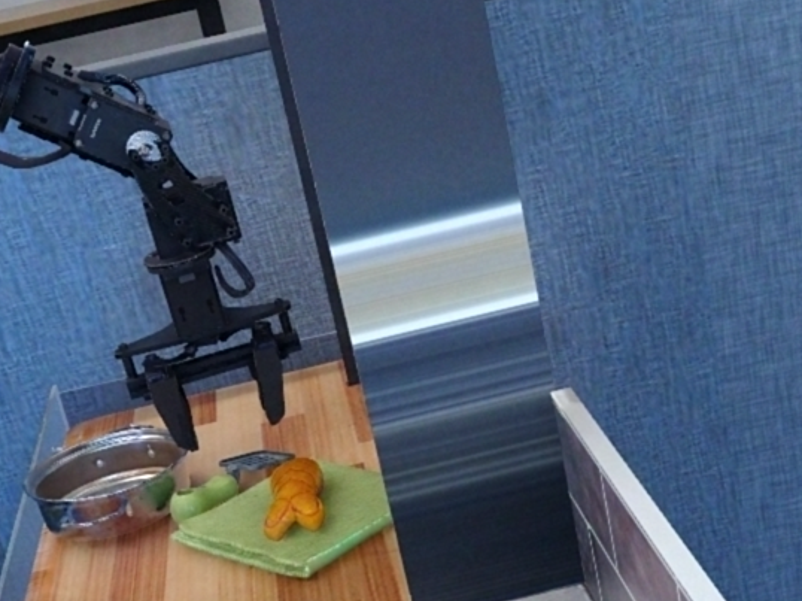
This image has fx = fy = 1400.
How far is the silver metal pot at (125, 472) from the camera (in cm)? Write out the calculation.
Real span ≈ 9.2 cm
Edges: (40, 512), (186, 455)
Apparent span = √((186 − 40)² + (512 − 455)²) = 157 px
Distance = focal length × real span ÷ apparent span = 1400 × 9.2 ÷ 157 = 82.0 cm
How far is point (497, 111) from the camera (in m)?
0.592
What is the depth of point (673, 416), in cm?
115.9
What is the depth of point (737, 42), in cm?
106.9
